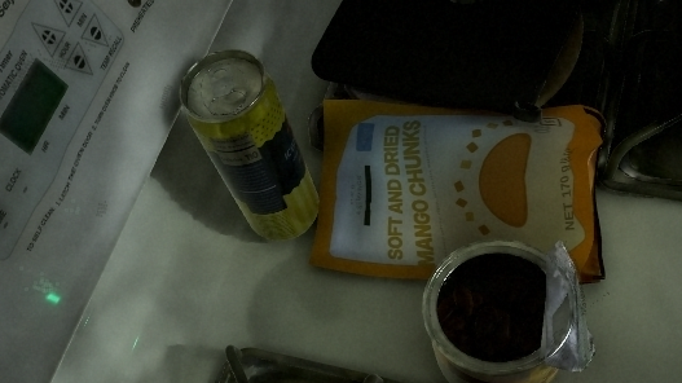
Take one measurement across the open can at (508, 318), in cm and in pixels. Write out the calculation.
True size: about 9.0 cm
Endpoints: (429, 335), (586, 303)
Size in the image = sqrt((586 - 429)^2 + (335 - 303)^2) = 160 px
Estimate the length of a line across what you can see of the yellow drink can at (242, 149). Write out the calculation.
True size: about 5.4 cm
Endpoints: (214, 164), (291, 126)
Size in the image = sqrt((291 - 214)^2 + (164 - 126)^2) = 86 px
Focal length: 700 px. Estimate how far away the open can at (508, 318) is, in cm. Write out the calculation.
Distance from the camera = focal length * true size / size in the image = 700 * 9.0 / 160 = 39.4 cm
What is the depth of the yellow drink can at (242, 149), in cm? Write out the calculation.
Distance from the camera = focal length * true size / size in the image = 700 * 5.4 / 86 = 44.0 cm
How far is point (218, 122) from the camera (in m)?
0.399
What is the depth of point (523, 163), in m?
0.439
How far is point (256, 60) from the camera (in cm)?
41.3
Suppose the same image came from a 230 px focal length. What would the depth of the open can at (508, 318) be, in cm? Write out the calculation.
Distance from the camera = focal length * true size / size in the image = 230 * 9.0 / 160 = 12.9 cm
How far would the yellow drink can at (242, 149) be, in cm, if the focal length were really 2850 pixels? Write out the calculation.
Distance from the camera = focal length * true size / size in the image = 2850 * 5.4 / 86 = 179.0 cm
